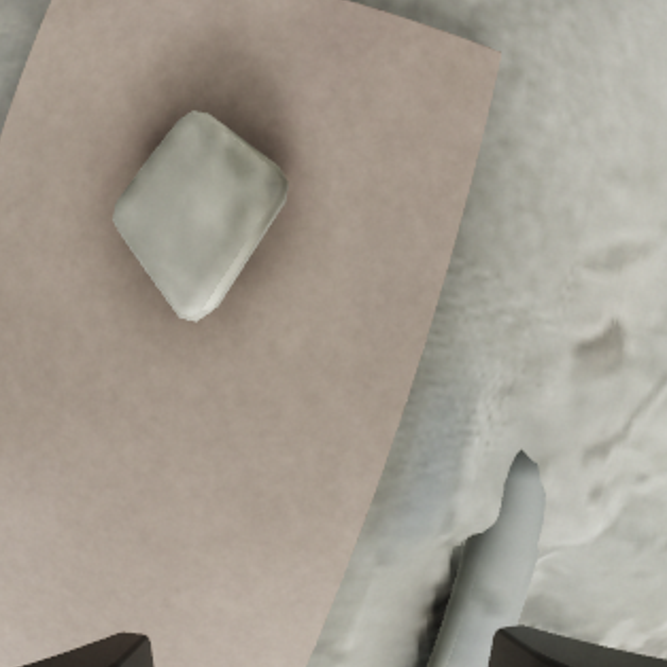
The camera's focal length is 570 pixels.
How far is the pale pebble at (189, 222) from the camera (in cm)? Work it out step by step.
Physical size ≈ 2.8 cm
Edge pixels: (150, 276), (248, 144)
Size in pixels = √((248 - 150)² + (276 - 144)²) = 164 px
Distance from the camera = focal length · physical size / size in pixels = 570 · 2.8 / 164 = 9.7 cm
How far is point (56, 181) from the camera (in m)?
0.11
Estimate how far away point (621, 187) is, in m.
0.12
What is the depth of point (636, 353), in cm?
12.3
